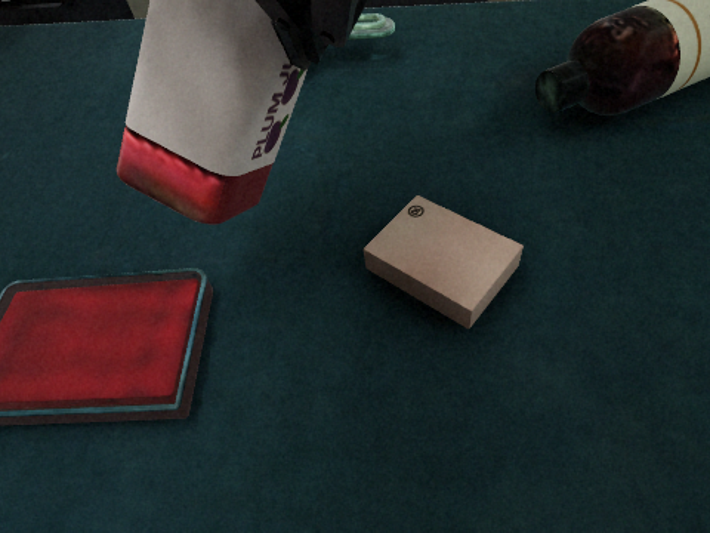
1. does the camera sit more than 50 cm from the point at x=641, y=350
True or false?
False.
2. Which one is deeper in the image, the small box at x=407, y=247 or the juice bottle at x=206, y=111?
The small box.
3. How far is the point at x=466, y=416 located from the juice bottle at x=206, y=111?
Around 17.9 cm.
4. Length of the straight line joining the small box at x=407, y=247 and the point at x=633, y=113?
Around 21.3 cm.
5. How far away from the viewer does the point at x=466, y=416 sit?
Around 23.8 cm.
6. How far into the scene is the point at x=150, y=126, counting from the camera?
Around 20.8 cm.
